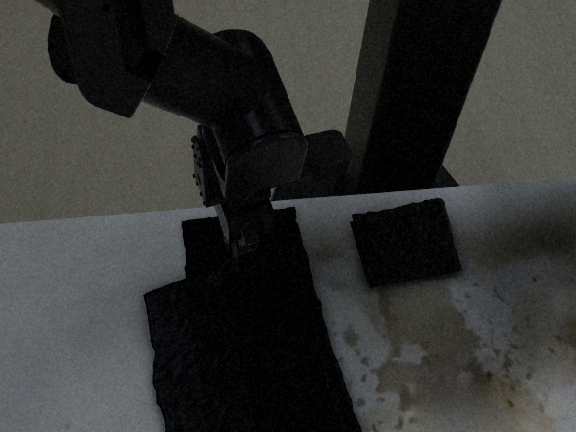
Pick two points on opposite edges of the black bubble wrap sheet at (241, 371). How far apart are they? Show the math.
Actual size ≈ 20.5 cm
Endpoints: (156, 395), (322, 349)
Size in pixels = sqrt((322 - 156)^2 + (395 - 349)^2) = 172 px
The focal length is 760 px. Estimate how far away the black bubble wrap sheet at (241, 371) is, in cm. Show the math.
Depth = focal length * actual size / size in pixels = 760 * 20.5 / 172 = 90.6 cm
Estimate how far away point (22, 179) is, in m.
1.912
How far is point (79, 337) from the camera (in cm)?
94.0
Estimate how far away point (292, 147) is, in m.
0.677
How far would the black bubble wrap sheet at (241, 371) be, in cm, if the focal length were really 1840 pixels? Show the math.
Depth = focal length * actual size / size in pixels = 1840 * 20.5 / 172 = 219.3 cm
